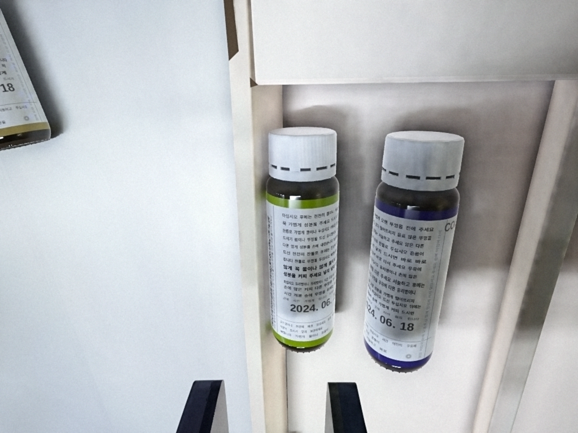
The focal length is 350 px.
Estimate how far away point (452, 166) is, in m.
0.094
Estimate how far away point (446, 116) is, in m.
0.109
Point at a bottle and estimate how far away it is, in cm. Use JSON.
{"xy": [316, 239], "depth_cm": 11.0}
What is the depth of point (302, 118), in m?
0.121
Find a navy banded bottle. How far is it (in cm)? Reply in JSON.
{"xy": [396, 268], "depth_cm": 10.5}
